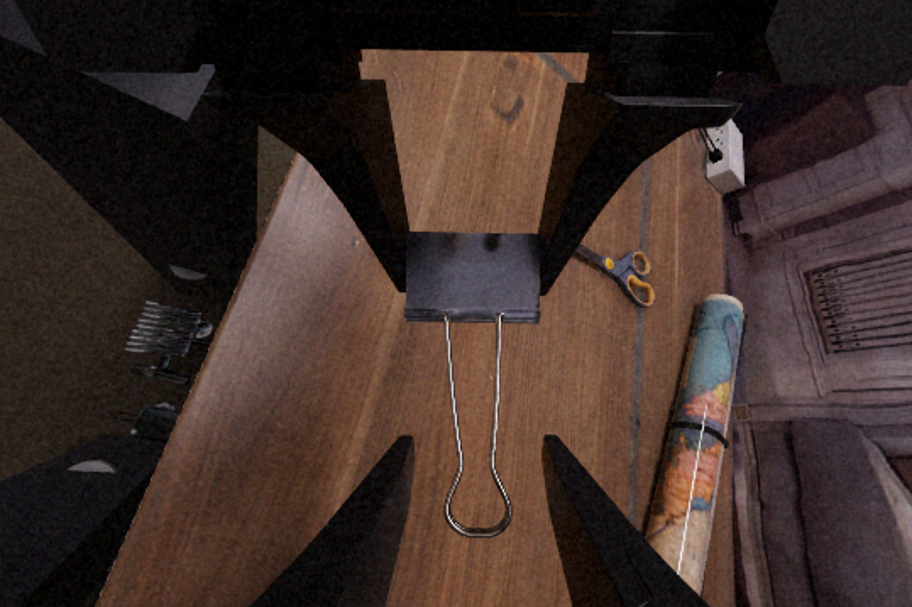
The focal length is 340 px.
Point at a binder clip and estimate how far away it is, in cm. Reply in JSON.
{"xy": [477, 266], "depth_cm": 12.7}
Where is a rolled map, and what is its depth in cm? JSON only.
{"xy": [697, 415], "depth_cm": 45.9}
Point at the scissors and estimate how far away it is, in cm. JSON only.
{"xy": [611, 267], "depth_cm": 45.7}
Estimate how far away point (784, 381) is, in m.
0.56
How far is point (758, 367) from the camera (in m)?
0.59
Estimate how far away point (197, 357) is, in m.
0.89
